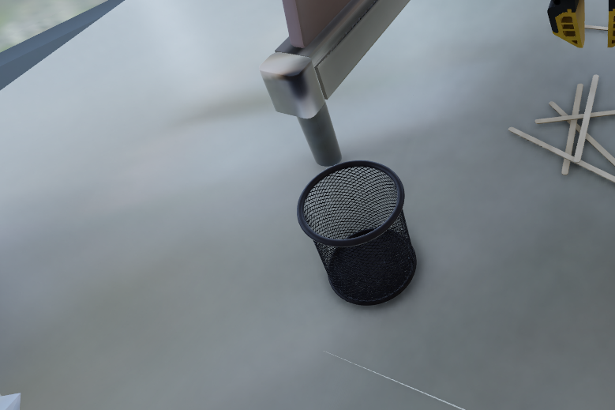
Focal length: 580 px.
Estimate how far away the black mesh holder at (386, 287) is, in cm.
50.8
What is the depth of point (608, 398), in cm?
42.1
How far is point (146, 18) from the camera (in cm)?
105.2
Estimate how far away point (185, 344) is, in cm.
52.9
